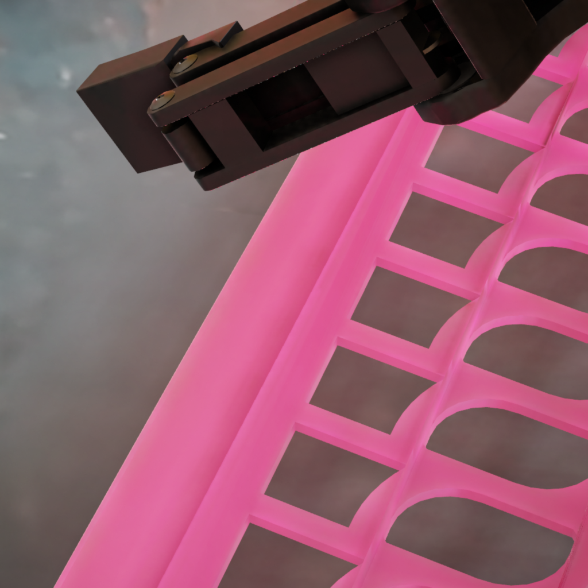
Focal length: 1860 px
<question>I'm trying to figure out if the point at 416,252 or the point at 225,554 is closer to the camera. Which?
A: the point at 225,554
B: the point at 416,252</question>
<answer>A: the point at 225,554</answer>
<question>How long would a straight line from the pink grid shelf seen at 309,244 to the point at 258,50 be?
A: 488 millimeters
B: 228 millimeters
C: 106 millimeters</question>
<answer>B: 228 millimeters</answer>
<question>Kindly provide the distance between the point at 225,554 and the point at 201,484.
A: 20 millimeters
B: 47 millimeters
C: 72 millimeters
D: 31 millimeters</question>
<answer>A: 20 millimeters</answer>
